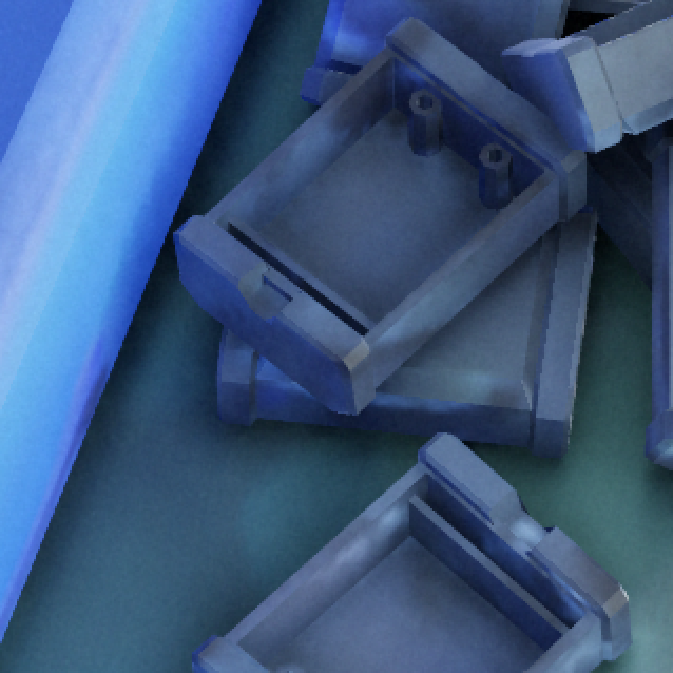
Q: How far off is pixel <501, 201> from whoever took this picture, in meters?
A: 0.617 metres
Q: Find the distance between pixel <604, 243> and the camera. Use meters.
A: 0.634 metres
Q: 0.47 metres: is pixel <148, 638> farther than that from the camera?
A: yes
